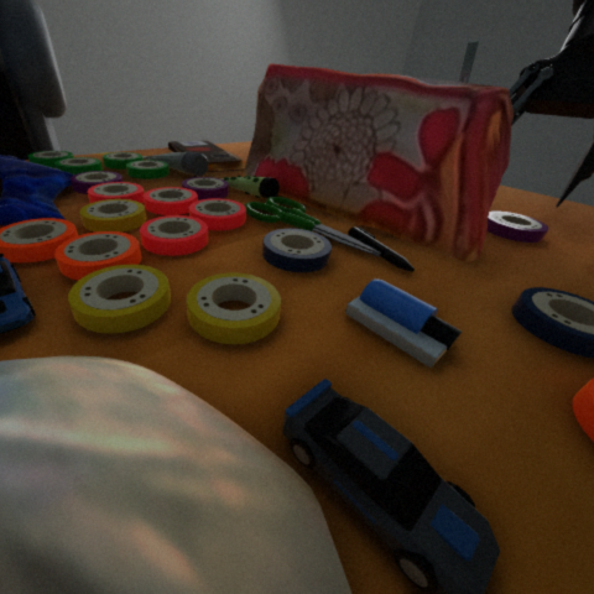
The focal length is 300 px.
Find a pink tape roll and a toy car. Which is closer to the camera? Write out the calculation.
Pink tape roll: at (168, 239), depth ~ 22.4 cm
Toy car: at (314, 423), depth ~ 10.6 cm
Compare the depths: 10.6 < 22.4
Answer: toy car
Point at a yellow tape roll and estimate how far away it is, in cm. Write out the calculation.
Location: (259, 322)
Edge pixels: (186, 308), (280, 308)
Size in pixels = 280 - 186 = 94 px
True size ~ 5.0 cm
Distance from the camera = focal length * true size / size in pixels = 300 * 5.0 / 94 = 16.0 cm
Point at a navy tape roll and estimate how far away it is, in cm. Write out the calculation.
Location: (306, 256)
Edge pixels: (262, 250), (331, 250)
Size in pixels = 331 - 262 = 69 px
True size ~ 5.1 cm
Distance from the camera = focal length * true size / size in pixels = 300 * 5.1 / 69 = 22.2 cm
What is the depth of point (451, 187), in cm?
24.5
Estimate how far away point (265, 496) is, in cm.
7.8
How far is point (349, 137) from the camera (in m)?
0.291
